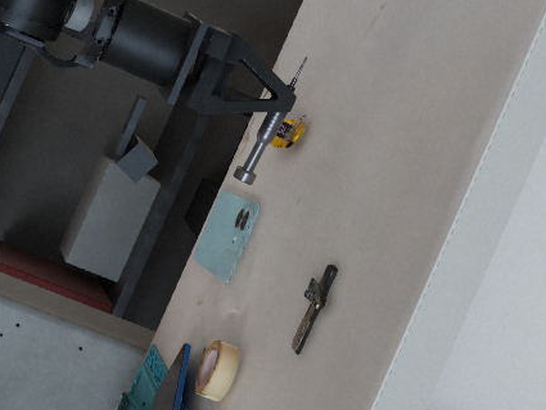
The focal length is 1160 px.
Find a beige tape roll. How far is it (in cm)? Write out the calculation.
Position in the image: (219, 364)
Edges: (207, 398), (227, 344)
Span in the image = sqrt((227 - 207)^2 + (398 - 344)^2) = 58 px
Actual span ≈ 4.6 cm
Depth = focal length * actual span / span in the image = 1160 * 4.6 / 58 = 92.0 cm
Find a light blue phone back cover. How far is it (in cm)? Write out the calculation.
Position in the image: (224, 260)
Edges: (209, 272), (242, 196)
Span in the image = sqrt((242 - 209)^2 + (272 - 196)^2) = 83 px
Actual span ≈ 8.0 cm
Depth = focal length * actual span / span in the image = 1160 * 8.0 / 83 = 111.8 cm
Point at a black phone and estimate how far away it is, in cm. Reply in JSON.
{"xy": [167, 408], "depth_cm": 100.4}
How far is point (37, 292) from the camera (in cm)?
142.5
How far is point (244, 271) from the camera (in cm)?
102.8
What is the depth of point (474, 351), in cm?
70.3
